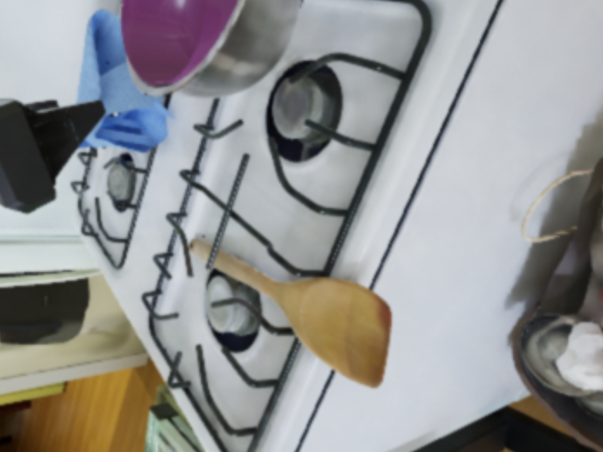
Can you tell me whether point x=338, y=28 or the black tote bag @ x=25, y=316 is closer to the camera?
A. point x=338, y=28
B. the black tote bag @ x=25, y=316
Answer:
A.
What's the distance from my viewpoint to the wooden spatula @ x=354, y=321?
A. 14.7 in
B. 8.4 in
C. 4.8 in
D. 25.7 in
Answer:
A.
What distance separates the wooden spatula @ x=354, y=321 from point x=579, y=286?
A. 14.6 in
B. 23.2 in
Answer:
A.
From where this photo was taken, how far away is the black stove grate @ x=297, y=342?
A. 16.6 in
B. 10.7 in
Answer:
A.
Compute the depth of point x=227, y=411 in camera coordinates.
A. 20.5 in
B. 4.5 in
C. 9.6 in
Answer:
A.
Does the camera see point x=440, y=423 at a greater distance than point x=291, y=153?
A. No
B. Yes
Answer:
B.
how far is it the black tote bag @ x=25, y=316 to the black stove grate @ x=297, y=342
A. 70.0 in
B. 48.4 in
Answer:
A.
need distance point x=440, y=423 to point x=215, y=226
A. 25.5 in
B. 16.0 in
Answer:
B.
